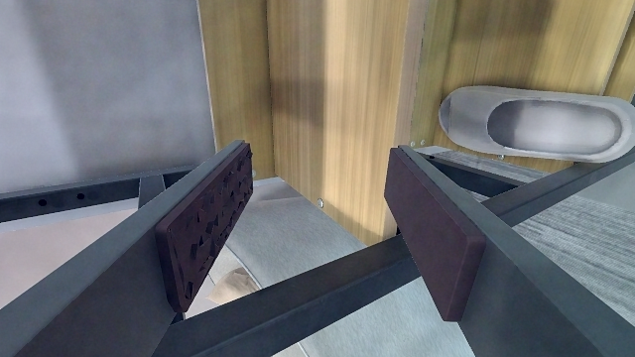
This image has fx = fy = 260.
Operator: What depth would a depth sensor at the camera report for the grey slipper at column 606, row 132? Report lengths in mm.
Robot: 341
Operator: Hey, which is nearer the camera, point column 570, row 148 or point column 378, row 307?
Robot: point column 570, row 148
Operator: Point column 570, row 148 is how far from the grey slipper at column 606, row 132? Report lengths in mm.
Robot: 39
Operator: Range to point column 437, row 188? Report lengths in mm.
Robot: 60
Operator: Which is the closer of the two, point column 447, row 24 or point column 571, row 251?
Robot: point column 447, row 24
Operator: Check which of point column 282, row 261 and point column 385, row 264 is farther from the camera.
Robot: point column 282, row 261
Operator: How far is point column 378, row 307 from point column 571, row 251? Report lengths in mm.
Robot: 498
